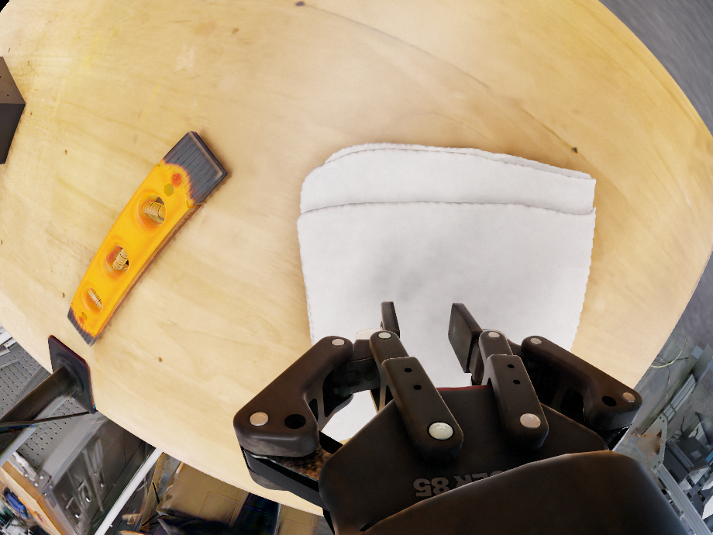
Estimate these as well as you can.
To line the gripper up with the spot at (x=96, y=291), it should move 0.257 m to the left and 0.004 m up.
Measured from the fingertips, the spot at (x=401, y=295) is 0.032 m away.
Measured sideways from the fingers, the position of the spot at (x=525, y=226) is 0.071 m to the right.
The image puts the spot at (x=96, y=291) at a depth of 0.197 m.
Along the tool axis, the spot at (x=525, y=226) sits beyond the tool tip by 0.029 m.
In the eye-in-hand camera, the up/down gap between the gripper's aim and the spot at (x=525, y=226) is 0.048 m up.
